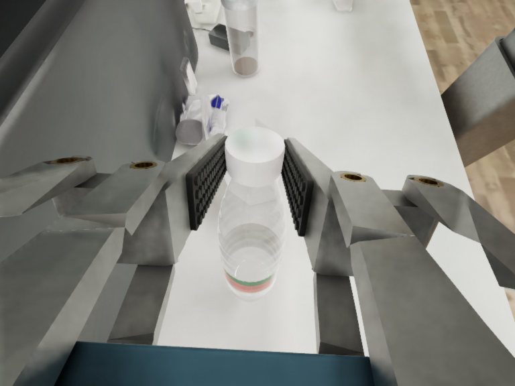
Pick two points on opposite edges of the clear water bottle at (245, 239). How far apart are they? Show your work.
Actual size: about 5.3 cm
Edge pixels: (218, 239), (284, 241)
Apparent size = sqrt((284 - 218)^2 + (241 - 239)^2) = 66 px
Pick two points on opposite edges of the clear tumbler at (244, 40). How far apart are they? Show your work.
Actual size: about 6.8 cm
Edge pixels: (228, 42), (259, 39)
Apparent size = sqrt((259 - 228)^2 + (42 - 39)^2) = 31 px
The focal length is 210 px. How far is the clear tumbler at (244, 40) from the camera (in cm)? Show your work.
Depth = focal length * actual size / apparent size = 210 * 6.8 / 31 = 46.1 cm
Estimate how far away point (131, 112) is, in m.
0.307
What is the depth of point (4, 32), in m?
0.283
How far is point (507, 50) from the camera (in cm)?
39.5
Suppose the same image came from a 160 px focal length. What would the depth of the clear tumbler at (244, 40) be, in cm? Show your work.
Depth = focal length * actual size / apparent size = 160 * 6.8 / 31 = 35.1 cm
